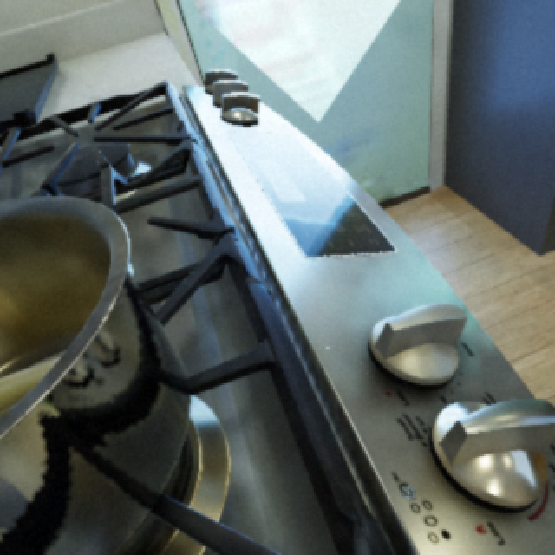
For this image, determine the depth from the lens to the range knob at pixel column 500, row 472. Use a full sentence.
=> The depth of the range knob at pixel column 500, row 472 is 7.4 in.
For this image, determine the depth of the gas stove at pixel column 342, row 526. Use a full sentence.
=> The depth of the gas stove at pixel column 342, row 526 is 7.0 in.
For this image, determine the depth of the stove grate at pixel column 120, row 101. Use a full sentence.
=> The depth of the stove grate at pixel column 120, row 101 is 27.2 in.
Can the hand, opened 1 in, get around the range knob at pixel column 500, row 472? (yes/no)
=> no
